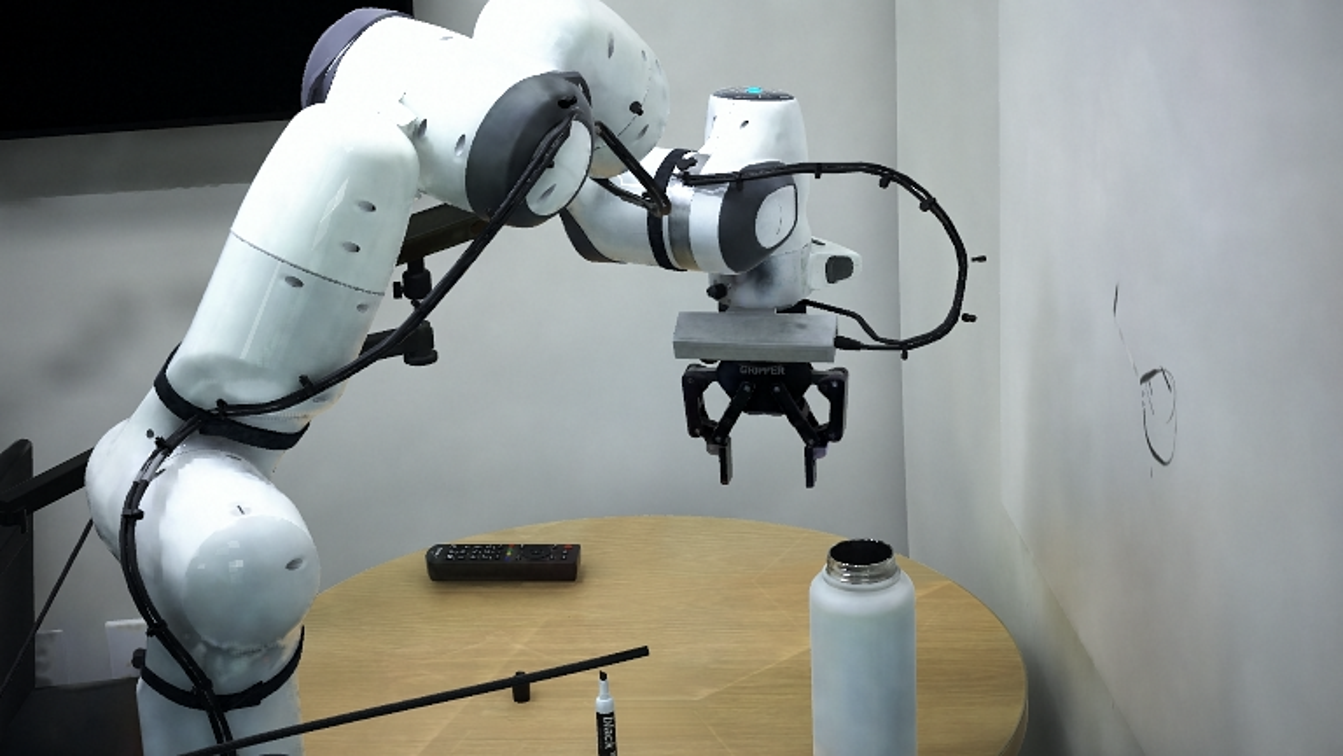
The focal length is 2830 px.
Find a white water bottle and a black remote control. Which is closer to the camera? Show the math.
White water bottle: pixel (862, 573), depth ≈ 238.5 cm
Black remote control: pixel (534, 557), depth ≈ 291.4 cm
Compare the depths: 238.5 < 291.4
Closer: white water bottle
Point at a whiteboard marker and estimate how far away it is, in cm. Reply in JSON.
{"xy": [604, 727], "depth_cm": 247.6}
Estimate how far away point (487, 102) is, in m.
1.874
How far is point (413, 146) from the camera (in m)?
1.878
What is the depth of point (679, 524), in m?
3.047
